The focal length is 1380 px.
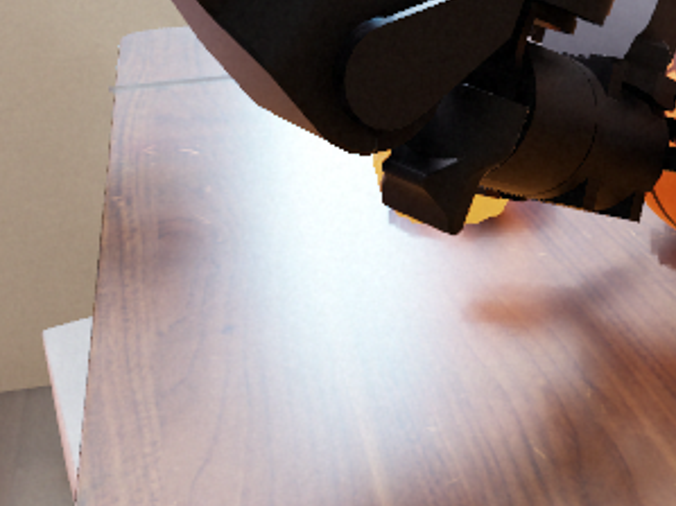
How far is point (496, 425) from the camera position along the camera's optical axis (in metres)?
0.54

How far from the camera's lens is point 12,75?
2412 mm

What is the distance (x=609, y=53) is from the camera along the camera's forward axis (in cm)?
54.3

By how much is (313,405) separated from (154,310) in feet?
0.45

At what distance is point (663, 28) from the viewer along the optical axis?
1.800 feet

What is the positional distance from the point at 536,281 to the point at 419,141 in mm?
202

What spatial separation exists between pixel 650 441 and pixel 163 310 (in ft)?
0.86

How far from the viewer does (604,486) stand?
0.49 meters

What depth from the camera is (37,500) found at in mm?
2235

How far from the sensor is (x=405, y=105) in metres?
0.45

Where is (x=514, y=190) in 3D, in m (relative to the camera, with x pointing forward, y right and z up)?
(0.519, 0.067, 0.024)

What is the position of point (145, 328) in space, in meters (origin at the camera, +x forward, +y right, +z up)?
(0.659, -0.090, -0.036)

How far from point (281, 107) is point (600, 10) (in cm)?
12.0

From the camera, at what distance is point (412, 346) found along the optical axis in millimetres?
614

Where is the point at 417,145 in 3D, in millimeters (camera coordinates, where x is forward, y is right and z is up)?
(489, 28, 38)

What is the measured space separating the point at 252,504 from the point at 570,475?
11.6 cm

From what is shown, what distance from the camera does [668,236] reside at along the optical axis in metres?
0.71
